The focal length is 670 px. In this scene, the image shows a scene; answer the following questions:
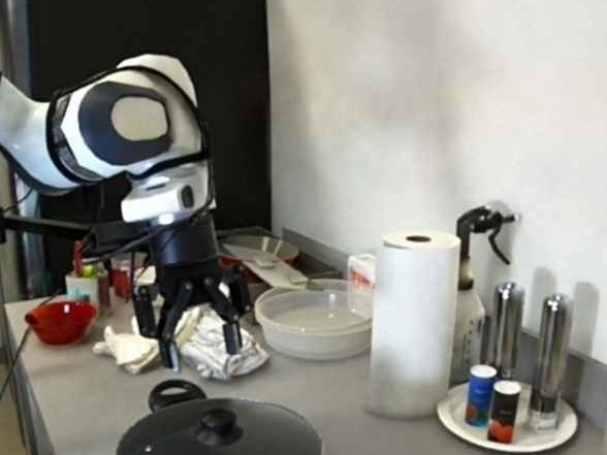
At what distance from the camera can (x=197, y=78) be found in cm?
176.3

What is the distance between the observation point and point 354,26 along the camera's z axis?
1.486 meters

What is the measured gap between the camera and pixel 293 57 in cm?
174.2

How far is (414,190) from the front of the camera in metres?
1.392

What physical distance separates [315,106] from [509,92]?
0.657 meters

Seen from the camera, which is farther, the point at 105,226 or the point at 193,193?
the point at 105,226

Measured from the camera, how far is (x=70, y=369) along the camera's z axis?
3.920 feet

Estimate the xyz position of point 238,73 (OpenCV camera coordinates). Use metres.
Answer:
(-0.172, -0.427, 1.821)

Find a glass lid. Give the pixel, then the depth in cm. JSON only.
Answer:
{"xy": [228, 449], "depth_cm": 71.9}

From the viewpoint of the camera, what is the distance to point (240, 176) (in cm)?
188.4

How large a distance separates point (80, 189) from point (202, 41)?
0.517 meters

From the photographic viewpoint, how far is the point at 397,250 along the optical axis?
98.8 cm

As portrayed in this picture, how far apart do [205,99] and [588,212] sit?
110.6cm

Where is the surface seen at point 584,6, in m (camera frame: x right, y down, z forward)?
(0.445, -0.341, 0.949)

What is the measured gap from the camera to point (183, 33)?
5.631ft

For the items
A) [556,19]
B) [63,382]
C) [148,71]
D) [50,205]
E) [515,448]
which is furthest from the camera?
[50,205]

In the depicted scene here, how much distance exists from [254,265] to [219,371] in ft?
1.286

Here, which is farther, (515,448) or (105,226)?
(515,448)
